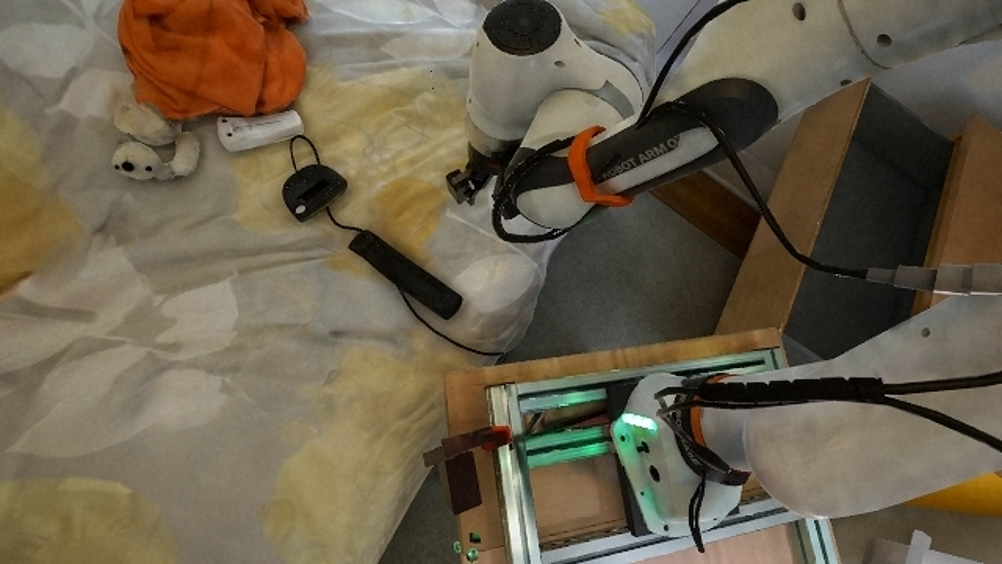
For the black electronic gadget @ column 313, row 182, the width is 9.7 cm.
The black electronic gadget @ column 313, row 182 sits 82.6 cm from the camera.
The distance between the camera and the cream plush bear comes out to 76.4 cm.
